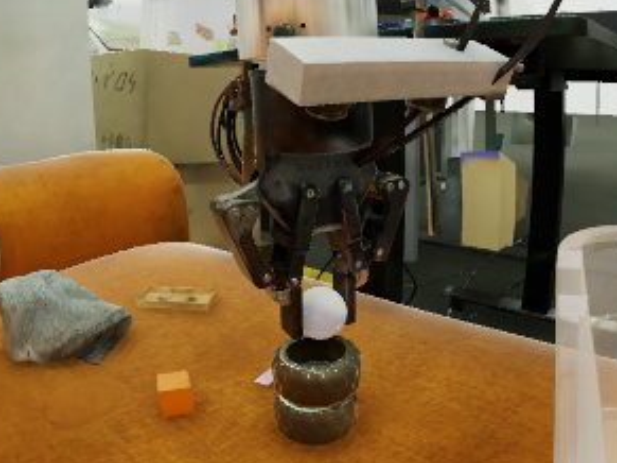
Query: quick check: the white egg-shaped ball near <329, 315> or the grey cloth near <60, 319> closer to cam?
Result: the white egg-shaped ball
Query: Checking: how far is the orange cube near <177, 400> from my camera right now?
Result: 0.378 m
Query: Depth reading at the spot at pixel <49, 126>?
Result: 0.896 m
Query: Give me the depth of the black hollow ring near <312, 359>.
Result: 0.380 m
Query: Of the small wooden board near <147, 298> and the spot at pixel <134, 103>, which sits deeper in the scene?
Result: the spot at pixel <134, 103>
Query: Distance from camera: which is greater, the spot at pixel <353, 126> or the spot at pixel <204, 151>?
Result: the spot at pixel <204, 151>
